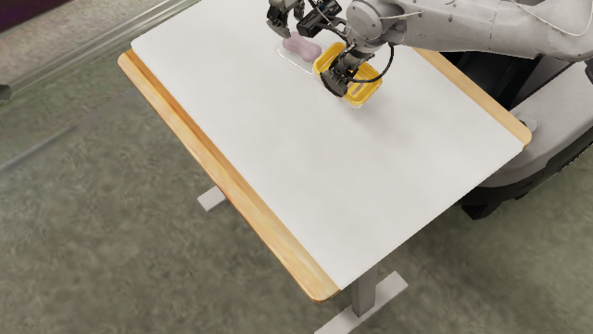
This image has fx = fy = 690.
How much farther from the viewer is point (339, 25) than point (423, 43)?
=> 0.51 m
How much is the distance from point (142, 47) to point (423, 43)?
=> 0.79 m
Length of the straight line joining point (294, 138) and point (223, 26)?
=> 0.37 m
